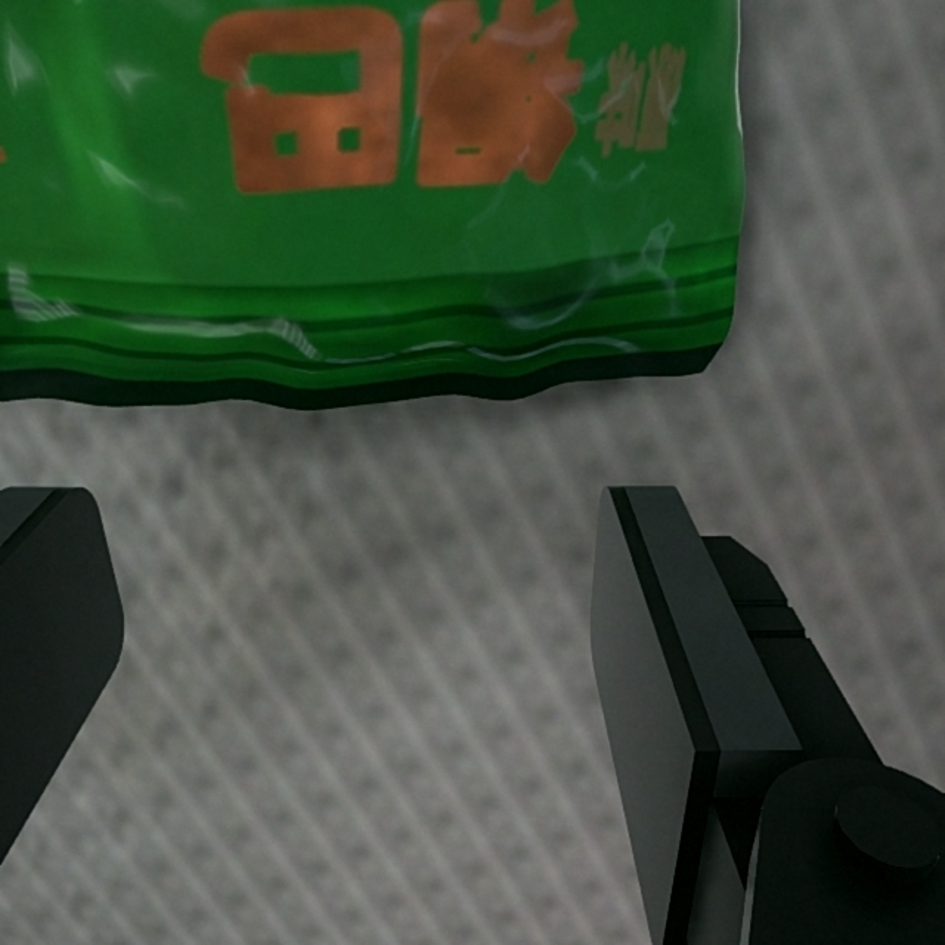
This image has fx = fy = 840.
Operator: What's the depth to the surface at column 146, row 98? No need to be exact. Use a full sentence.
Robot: From the viewpoint of this photo, the surface at column 146, row 98 is 3 inches away.
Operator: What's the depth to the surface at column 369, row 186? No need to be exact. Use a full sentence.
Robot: From the viewpoint of this photo, the surface at column 369, row 186 is 3 inches away.
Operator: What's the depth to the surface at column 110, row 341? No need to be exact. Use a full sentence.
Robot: From the viewpoint of this photo, the surface at column 110, row 341 is 4 inches away.
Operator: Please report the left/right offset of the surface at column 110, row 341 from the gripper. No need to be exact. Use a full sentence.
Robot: The TCP must translate sideways to align with the surface at column 110, row 341, by 1 inch left.
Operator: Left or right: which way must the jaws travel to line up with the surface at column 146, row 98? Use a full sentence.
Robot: The surface at column 146, row 98 is positioned to the gripper's left.
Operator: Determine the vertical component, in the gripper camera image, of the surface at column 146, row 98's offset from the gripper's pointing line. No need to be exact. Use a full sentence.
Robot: Viewed through the wrist-mounted camera, the surface at column 146, row 98 is displaced vertically from the gripper's boresight by 2 inches up.
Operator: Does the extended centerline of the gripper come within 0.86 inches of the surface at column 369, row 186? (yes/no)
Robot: no
